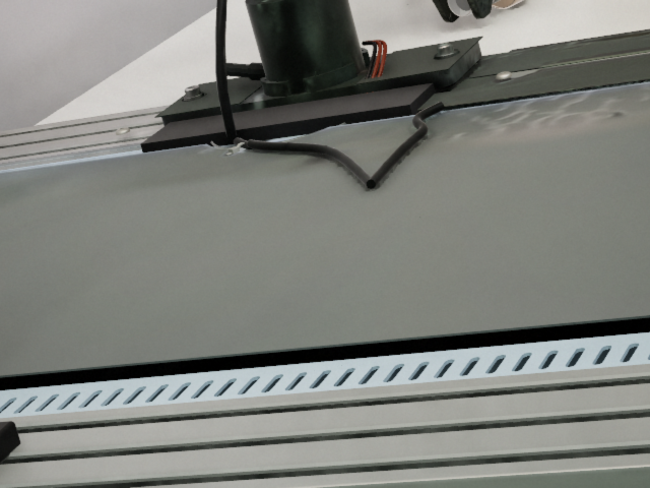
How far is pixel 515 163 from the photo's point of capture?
1.107 meters

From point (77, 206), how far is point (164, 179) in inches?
2.05

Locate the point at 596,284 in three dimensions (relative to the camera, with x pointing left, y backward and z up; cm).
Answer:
(-11.3, -90.7, -1.7)

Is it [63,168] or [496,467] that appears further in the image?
[63,168]

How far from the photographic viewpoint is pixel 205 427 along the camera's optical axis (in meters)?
0.866

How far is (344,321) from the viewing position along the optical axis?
0.940 meters

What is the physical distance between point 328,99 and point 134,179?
13.4cm

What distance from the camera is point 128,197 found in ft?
4.041

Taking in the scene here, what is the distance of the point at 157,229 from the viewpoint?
115.4 centimetres

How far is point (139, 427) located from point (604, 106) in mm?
391

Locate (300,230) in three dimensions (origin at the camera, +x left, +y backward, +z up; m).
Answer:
(0.012, -1.087, 0.007)

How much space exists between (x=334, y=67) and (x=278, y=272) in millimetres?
324

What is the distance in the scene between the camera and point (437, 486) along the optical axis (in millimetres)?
765

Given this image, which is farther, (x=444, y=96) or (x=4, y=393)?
(x=444, y=96)

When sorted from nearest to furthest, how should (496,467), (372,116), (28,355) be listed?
(496,467) < (28,355) < (372,116)

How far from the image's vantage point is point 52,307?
1.066m

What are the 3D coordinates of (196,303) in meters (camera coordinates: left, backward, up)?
(0.060, -1.016, -0.028)

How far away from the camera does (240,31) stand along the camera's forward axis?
165.7cm

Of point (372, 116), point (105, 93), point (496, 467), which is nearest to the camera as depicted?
point (496, 467)

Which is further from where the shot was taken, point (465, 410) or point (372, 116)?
point (372, 116)

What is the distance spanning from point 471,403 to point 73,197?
19.35 inches

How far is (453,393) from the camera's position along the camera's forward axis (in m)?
0.841

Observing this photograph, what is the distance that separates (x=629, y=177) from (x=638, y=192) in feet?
0.089
